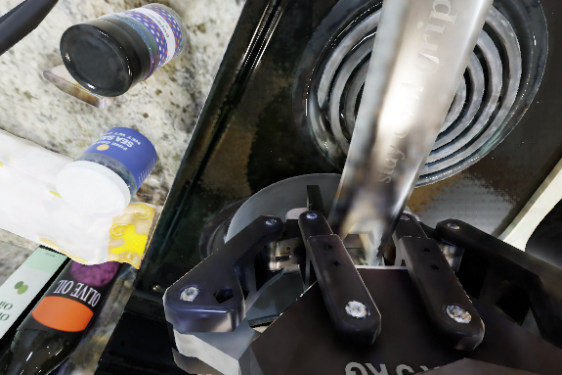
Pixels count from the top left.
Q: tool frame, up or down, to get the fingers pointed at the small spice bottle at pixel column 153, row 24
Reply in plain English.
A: In the tool frame, the vertical direction toward the small spice bottle at pixel column 153, row 24 is up.
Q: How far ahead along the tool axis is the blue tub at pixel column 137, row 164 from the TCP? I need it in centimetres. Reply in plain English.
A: To be level with the blue tub at pixel column 137, row 164, the gripper must still advance 11.8 cm.
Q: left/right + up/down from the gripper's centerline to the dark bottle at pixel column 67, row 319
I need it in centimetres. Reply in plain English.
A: To face the dark bottle at pixel column 67, row 319 head-on, the hand should translate 31.0 cm left and 21.9 cm down.
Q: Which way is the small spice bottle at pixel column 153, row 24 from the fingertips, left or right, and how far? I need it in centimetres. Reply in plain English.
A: The left/right gap between the gripper fingers and the small spice bottle at pixel column 153, row 24 measures 13.2 cm left.
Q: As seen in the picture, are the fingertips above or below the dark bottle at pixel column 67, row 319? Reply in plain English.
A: The fingertips appear above the dark bottle at pixel column 67, row 319 in the picture.
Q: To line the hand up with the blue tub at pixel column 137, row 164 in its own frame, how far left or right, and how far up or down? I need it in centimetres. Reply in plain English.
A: To center the blue tub at pixel column 137, row 164 on the tool axis, the gripper moves 19.4 cm left and 2.0 cm down.
